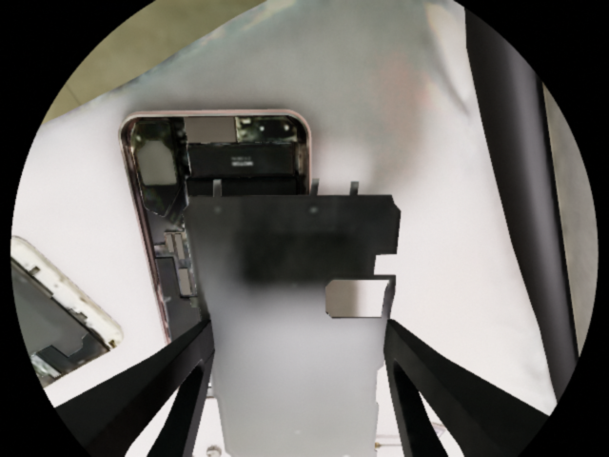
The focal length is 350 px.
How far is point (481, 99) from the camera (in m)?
0.194
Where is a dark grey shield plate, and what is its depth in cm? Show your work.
Pixel: (280, 367)
Endpoints: (201, 317), (389, 317)
Size in the image = 389 − 201 = 188 px
Real size ≈ 6.9 cm
Distance = focal length × real size / size in the image = 350 × 6.9 / 188 = 12.8 cm
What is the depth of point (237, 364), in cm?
13.5
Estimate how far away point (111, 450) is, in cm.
6.6
